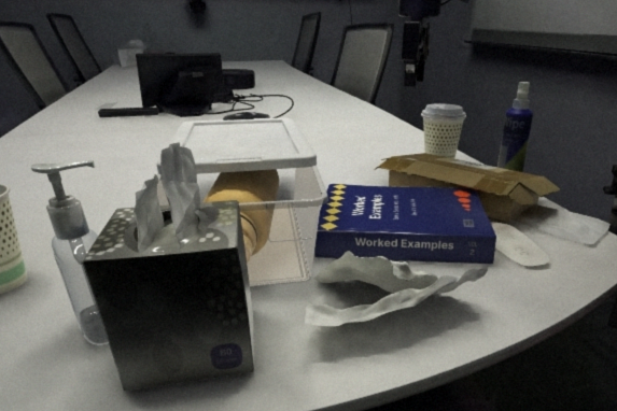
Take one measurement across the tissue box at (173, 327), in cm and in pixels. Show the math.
Actual size ≈ 13.6 cm
Opposite edges: (160, 231), (181, 382)
Size in the image = sqrt((181 - 160)^2 + (382 - 231)^2) = 152 px
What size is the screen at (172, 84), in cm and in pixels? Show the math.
Actual size ≈ 26.4 cm
Opposite edges: (140, 85), (223, 84)
Size in the image = sqrt((223 - 140)^2 + (85 - 84)^2) = 83 px
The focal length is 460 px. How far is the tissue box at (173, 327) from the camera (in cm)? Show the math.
Depth = focal length * actual size / size in the image = 460 * 13.6 / 152 = 41.2 cm
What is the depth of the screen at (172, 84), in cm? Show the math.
Depth = focal length * actual size / size in the image = 460 * 26.4 / 83 = 146.3 cm
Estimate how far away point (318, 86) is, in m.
2.195
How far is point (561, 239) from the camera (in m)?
0.689
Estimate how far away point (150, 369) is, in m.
0.397
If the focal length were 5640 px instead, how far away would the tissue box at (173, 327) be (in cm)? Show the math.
Depth = focal length * actual size / size in the image = 5640 * 13.6 / 152 = 504.6 cm
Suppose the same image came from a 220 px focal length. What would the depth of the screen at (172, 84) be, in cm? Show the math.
Depth = focal length * actual size / size in the image = 220 * 26.4 / 83 = 70.0 cm
